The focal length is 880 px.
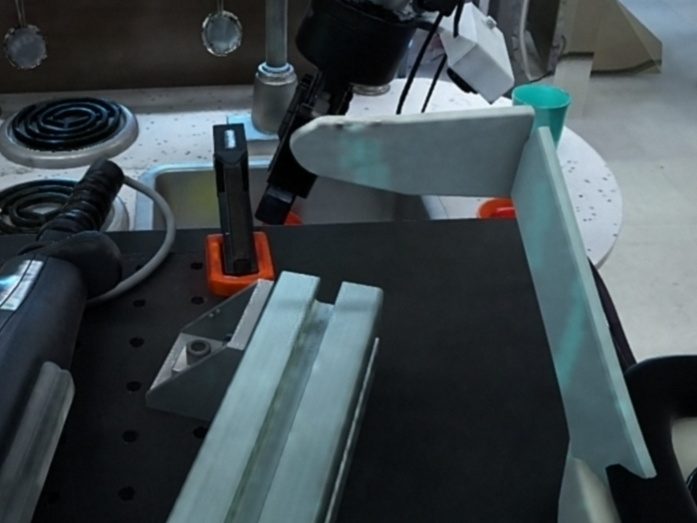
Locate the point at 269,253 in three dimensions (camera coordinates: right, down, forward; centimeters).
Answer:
(-3.6, -0.4, 39.2)

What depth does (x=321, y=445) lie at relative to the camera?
0.263 metres

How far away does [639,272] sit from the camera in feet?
5.488

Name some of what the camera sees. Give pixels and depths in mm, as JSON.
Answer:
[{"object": "faucet", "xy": [278, 15], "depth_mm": 742}, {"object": "hanging skimmer", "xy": [21, 51], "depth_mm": 801}]

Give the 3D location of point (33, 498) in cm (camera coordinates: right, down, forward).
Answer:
(-8.9, 6.7, 24.6)

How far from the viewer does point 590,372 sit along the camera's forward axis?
0.783 feet

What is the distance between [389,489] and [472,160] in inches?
4.86

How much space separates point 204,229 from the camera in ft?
1.450

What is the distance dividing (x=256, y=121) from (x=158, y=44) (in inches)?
7.06

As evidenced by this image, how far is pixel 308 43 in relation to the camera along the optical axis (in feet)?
1.877

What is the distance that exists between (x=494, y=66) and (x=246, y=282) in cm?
24.6

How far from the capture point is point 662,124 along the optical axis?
218.4 cm

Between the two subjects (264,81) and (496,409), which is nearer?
(496,409)

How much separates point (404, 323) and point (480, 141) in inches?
5.74

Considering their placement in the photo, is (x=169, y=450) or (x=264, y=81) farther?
(x=264, y=81)

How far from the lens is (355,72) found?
0.569 meters

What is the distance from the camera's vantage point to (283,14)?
0.744 metres
